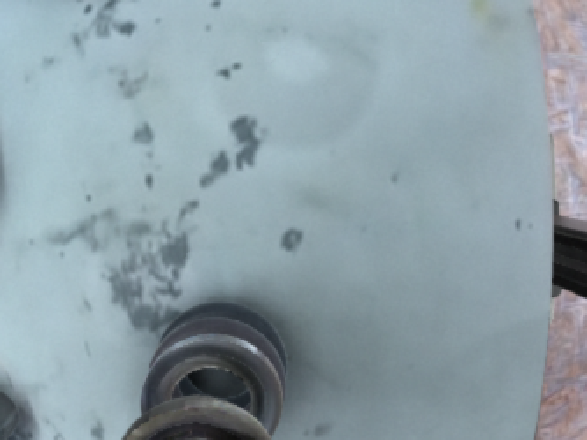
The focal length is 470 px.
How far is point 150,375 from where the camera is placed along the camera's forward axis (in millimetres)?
127

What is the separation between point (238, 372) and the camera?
13.1 centimetres

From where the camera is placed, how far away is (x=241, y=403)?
0.148 m

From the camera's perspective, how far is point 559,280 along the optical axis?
26.01 inches

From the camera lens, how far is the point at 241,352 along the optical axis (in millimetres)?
128
